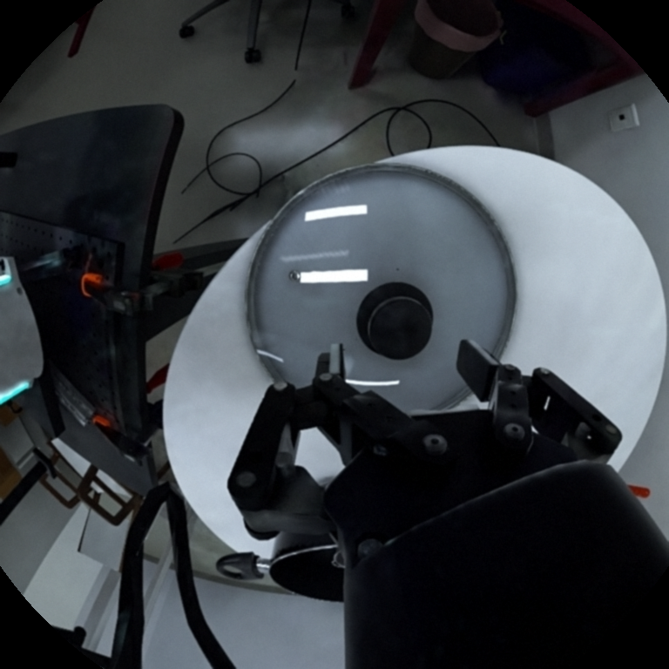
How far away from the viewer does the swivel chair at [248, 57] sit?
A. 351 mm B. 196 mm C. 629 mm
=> C
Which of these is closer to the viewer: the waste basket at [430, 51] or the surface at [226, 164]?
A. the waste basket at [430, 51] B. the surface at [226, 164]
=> A
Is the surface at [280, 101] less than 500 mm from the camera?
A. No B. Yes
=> A
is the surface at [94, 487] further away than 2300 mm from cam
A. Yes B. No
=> B
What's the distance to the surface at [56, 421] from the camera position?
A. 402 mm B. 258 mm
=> B
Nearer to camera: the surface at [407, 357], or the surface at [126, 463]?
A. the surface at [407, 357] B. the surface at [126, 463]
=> A
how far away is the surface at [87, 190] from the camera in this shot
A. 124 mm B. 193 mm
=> B
